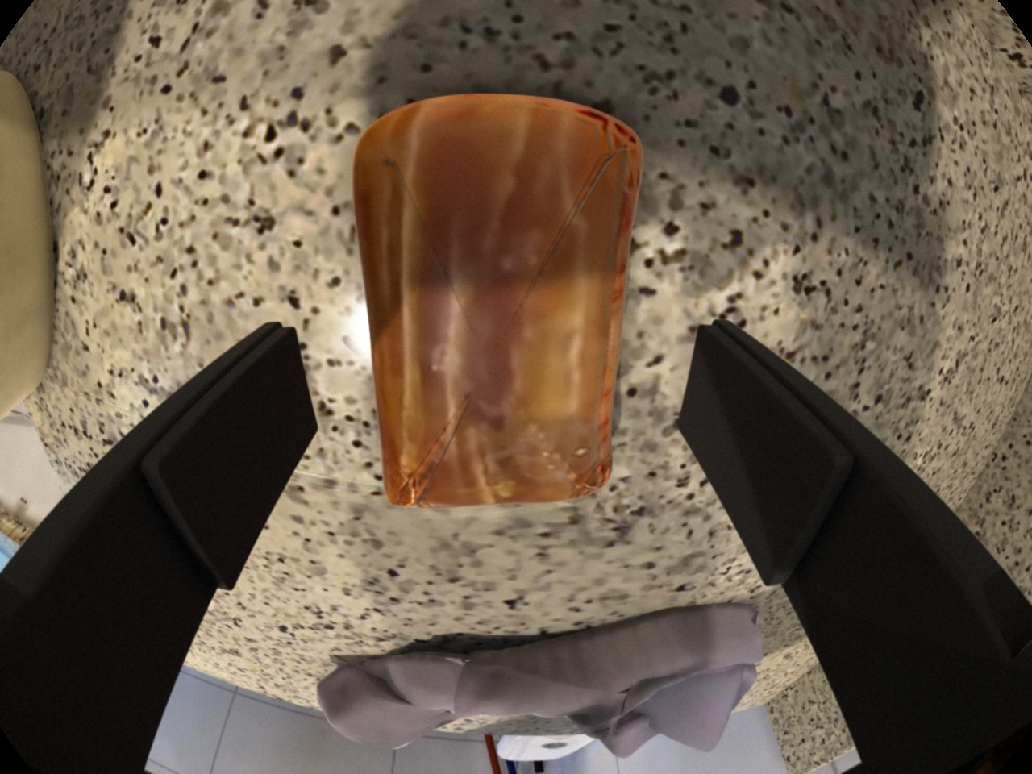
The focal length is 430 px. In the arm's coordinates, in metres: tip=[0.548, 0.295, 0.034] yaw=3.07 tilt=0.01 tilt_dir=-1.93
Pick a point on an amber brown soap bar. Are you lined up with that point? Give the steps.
Amber brown soap bar: at (488, 405)
Going straight down, the gripper lands at: (496, 347)
Error right in the picture ≈ -0.002 m
Error up in the picture ≈ -0.014 m
Picture right, in the arm's axes = (cos(yaw), sin(yaw)) = (cos(3.07), sin(3.07)) = (-0.997, 0.072)
Picture up, in the arm's axes = (-sin(yaw), cos(yaw)) = (-0.072, -0.997)
Move = error right * picture right + error up * picture up = -0.002 * (-0.997, 0.072) + (-0.014) * (-0.072, -0.997) = (0.003, 0.014) m
Goal = tip + move = (0.548, 0.295) + (0.003, 0.014) = (0.551, 0.309) m
Length of the move = sqrt(0.003^2 + 0.014^2) = 0.014 m
Lined up (within 0.02 m)? 0.014 < 0.02, so yes
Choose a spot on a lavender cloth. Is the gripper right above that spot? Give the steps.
Lavender cloth: at (579, 672)
Going straight down, the gripper lands at: (496, 347)
Error right in the picture ≈ 0.037 m
Error up in the picture ≈ -0.171 m
Picture right, in the arm's axes = (cos(yaw), sin(yaw)) = (cos(3.07), sin(3.07)) = (-0.997, 0.072)
Picture up, in the arm's axes = (-sin(yaw), cos(yaw)) = (-0.072, -0.997)
Move = error right * picture right + error up * picture up = 0.037 * (-0.997, 0.072) + (-0.171) * (-0.072, -0.997) = (-0.025, 0.173) m
Goal = tip + move = (0.548, 0.295) + (-0.025, 0.173) = (0.523, 0.468) m
Length of the move = sqrt((-0.025)^2 + 0.173^2) = 0.175 m
Lined up (within 0.02 m)? 0.175 >= 0.02, so no
